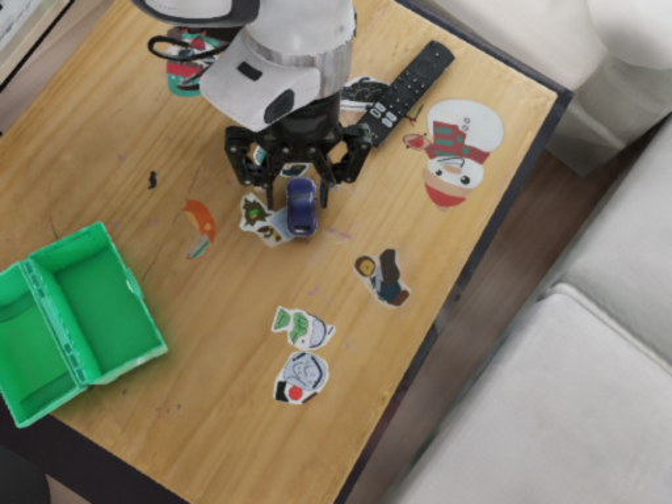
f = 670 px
From this vantage point, how far off is the green box at column 76, row 313? Answer: 2.2 ft or so.
Where along the depth axis is the black remote control at column 381, row 126, counting from the camera? Answer: Somewhere near 2.5 ft.
What's the camera's distance to the point at column 45, row 484? Answer: 4.8 ft from the camera.
I'd like the distance from the camera to the point at column 662, row 131. Answer: It's 4.9 ft away.
